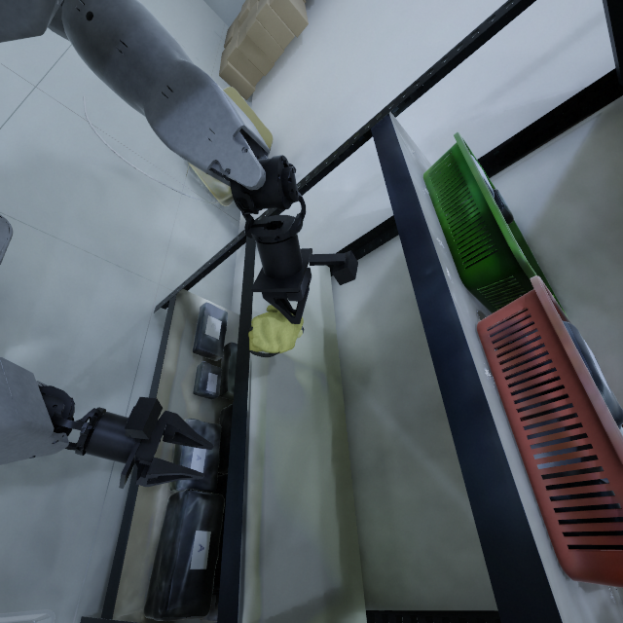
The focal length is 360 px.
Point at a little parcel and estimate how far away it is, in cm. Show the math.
Pixel: (213, 374)
Edges: (205, 398), (210, 364)
Span in the image = √((210 − 205)² + (398 − 364)²) = 34 px
Physical span ≈ 10.5 cm
Distance from the camera = focal length × physical span ÷ span in the image = 360 × 10.5 ÷ 34 = 111.2 cm
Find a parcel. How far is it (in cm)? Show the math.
Pixel: (209, 324)
Edges: (206, 358), (215, 305)
Span in the image = √((215 − 206)² + (358 − 305)²) = 54 px
Physical span ≈ 19.0 cm
Distance from the camera = focal length × physical span ÷ span in the image = 360 × 19.0 ÷ 54 = 126.7 cm
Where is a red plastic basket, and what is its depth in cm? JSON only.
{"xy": [567, 360], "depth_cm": 38.6}
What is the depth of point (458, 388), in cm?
42.0
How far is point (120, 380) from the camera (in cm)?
109.0
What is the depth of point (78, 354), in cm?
103.4
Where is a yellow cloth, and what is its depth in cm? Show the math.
Pixel: (276, 341)
Edges: (251, 325), (295, 342)
Span in the image = √((295 − 251)² + (342 − 325)²) = 47 px
Physical span ≈ 7.9 cm
Distance from the camera = focal length × physical span ÷ span in the image = 360 × 7.9 ÷ 47 = 60.5 cm
